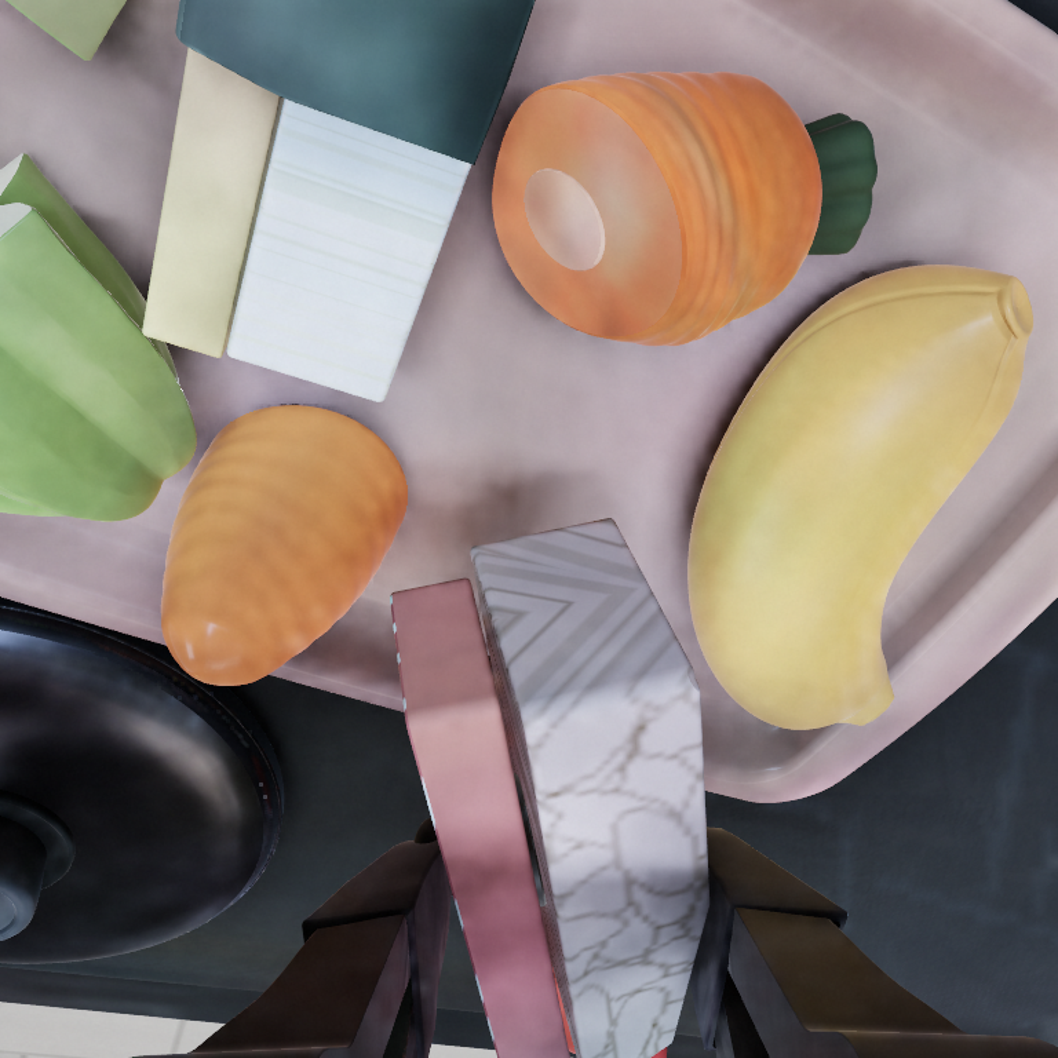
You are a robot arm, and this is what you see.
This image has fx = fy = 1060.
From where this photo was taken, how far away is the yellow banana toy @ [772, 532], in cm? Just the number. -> 15.9
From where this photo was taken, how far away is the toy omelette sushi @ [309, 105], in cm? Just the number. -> 10.8
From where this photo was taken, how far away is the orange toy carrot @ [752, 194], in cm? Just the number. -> 12.7
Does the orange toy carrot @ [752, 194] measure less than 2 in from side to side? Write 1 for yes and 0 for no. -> 1
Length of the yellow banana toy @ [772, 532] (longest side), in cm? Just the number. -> 8.0
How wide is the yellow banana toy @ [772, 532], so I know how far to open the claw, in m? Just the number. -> 0.033
